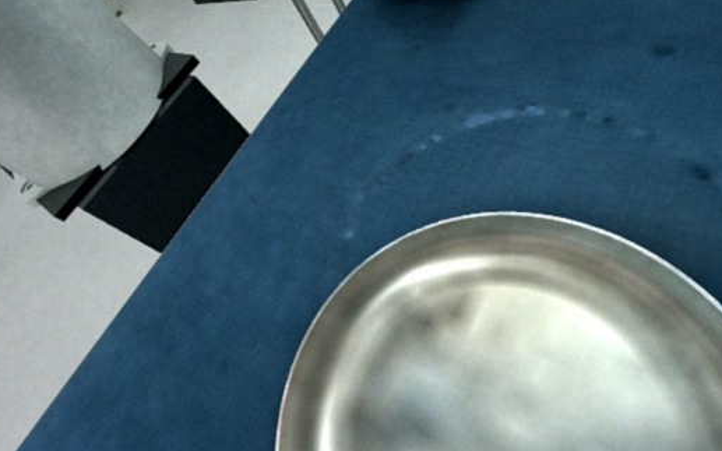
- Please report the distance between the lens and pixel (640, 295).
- 5.0 in
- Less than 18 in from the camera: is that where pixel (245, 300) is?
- yes
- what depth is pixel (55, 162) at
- 12.6 in
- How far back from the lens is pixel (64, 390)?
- 8.7 in
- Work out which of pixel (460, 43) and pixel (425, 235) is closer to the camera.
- pixel (425, 235)
